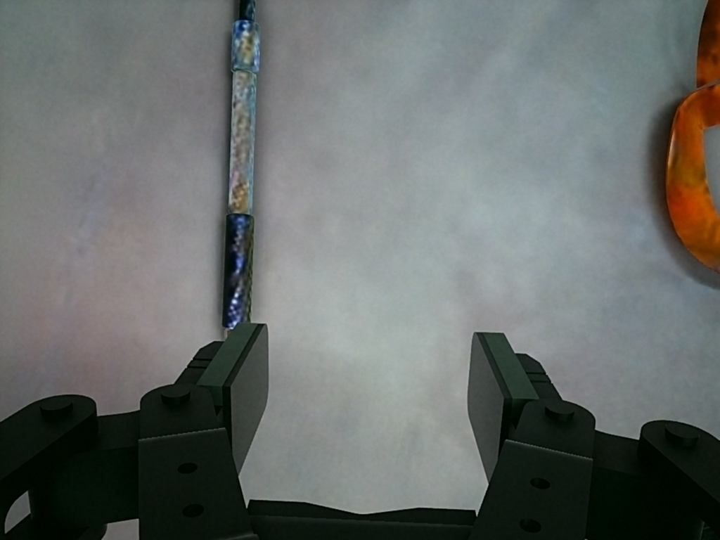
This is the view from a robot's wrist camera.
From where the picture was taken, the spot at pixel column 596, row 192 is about 24.0 cm away.
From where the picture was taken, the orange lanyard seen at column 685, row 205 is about 23.2 cm away.
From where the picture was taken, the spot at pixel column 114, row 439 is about 10.7 cm away.
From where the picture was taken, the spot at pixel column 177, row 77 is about 24.3 cm away.
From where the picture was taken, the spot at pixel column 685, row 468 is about 9.5 cm away.
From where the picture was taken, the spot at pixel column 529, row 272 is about 24.0 cm away.
